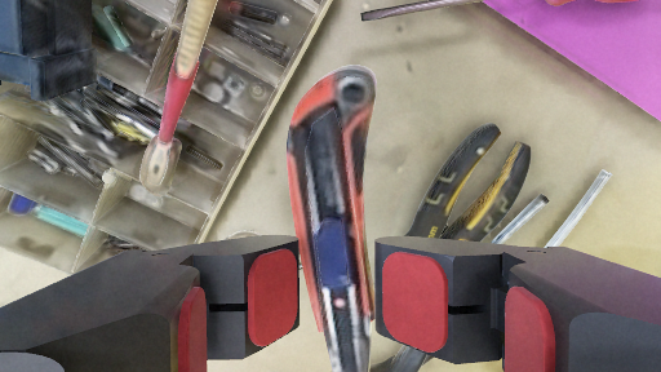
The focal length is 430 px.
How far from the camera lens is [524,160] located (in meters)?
0.26

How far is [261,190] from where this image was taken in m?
0.29

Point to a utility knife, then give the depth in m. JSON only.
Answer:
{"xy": [314, 182], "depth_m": 0.177}

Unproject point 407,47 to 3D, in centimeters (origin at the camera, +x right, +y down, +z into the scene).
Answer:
(4.5, -8.1, 25.2)

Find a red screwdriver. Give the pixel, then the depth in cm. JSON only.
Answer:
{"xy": [400, 10], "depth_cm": 21.1}

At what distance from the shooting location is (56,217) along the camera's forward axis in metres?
0.29

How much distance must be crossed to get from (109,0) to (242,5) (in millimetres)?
73

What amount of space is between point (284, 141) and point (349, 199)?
111mm

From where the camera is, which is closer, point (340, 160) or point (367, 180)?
point (340, 160)

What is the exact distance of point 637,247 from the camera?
300mm

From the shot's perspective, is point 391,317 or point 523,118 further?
point 523,118

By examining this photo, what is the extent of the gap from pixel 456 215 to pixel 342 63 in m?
0.13

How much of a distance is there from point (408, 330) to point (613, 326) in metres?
0.09

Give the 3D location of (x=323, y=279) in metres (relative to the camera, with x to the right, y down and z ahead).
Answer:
(-0.003, 0.042, 0.195)

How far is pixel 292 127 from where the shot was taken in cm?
16.9

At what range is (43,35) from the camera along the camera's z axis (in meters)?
0.17

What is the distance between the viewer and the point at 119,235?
259mm

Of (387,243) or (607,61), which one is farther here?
(607,61)

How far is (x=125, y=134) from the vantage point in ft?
0.88
